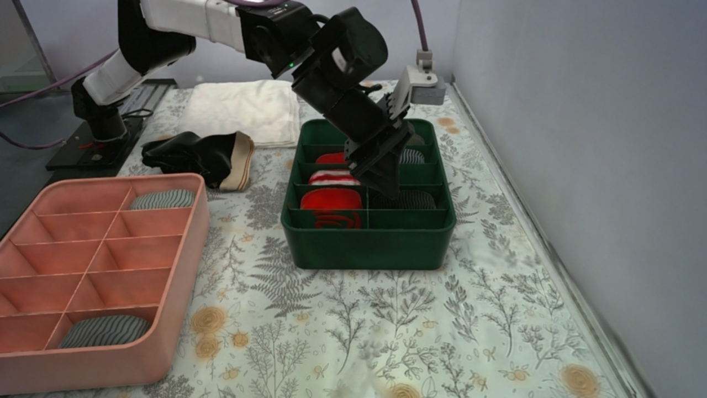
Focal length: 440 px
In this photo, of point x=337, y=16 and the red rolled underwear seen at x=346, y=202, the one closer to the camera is point x=337, y=16.
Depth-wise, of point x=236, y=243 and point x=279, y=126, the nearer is point x=236, y=243.
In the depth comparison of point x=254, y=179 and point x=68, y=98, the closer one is point x=254, y=179.
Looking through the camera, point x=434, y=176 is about 29.0 in away.
